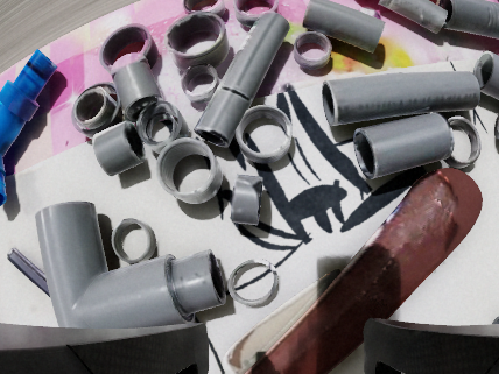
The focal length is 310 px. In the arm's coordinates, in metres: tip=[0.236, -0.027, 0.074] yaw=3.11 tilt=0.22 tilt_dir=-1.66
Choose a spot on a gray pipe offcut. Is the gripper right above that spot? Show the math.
Gray pipe offcut: pixel (414, 7)
Where the gripper would land: (281, 301)
Gap right in the picture ≈ 0.085 m
Gap up in the picture ≈ 0.175 m
Picture right, in the arm's axes = (cos(yaw), sin(yaw)) = (cos(3.11), sin(3.11)) = (-1.000, 0.032)
Picture up, in the arm's axes = (-sin(yaw), cos(yaw)) = (-0.032, -1.000)
Move = gap right * picture right + gap up * picture up = 0.085 * (-1.000, 0.032) + 0.175 * (-0.032, -1.000) = (-0.091, -0.172) m
Target = tip + move = (0.236, -0.027) + (-0.091, -0.172) = (0.145, -0.199) m
Length of the move = sqrt((-0.091)^2 + (-0.172)^2) = 0.195 m
Lined up (within 0.02 m)? 0.195 >= 0.02, so no
